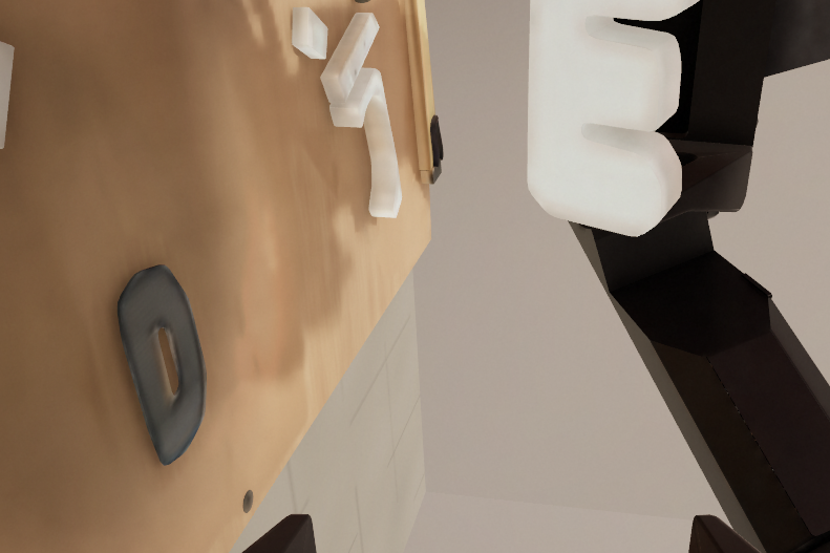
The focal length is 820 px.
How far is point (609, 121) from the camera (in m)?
0.18
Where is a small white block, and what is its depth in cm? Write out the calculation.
Pixel: (312, 45)
Edges: (309, 7), (309, 56)
Size in the image = 56 - 7 = 49 px
True size ~ 2.2 cm
Distance from the camera = focal length * true size / size in the image = 820 * 2.2 / 49 = 36.8 cm
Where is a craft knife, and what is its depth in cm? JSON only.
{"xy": [428, 164], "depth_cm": 55.5}
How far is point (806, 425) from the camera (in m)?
0.47
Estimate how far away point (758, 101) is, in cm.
24.5
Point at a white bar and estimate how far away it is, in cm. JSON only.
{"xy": [335, 85], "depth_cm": 37.5}
